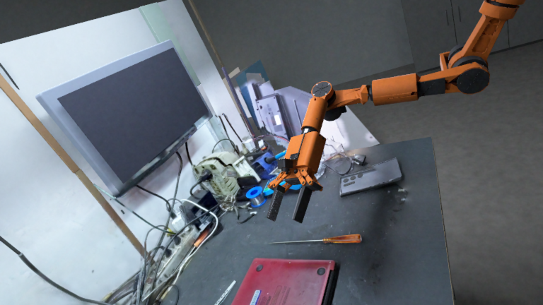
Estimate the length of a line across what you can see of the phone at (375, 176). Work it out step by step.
Real span ≈ 17.3 cm
Edges: (340, 188), (399, 168)
Span in the image = √((399 - 340)² + (188 - 168)²) = 62 px
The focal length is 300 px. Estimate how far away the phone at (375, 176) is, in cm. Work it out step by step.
Distance = focal length × real span / span in the image = 300 × 17.3 / 62 = 83.7 cm
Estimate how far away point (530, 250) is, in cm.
123.7
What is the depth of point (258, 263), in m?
0.736
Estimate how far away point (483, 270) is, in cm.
124.4
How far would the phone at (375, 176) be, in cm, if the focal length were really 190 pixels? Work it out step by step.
Distance = focal length × real span / span in the image = 190 × 17.3 / 62 = 53.0 cm
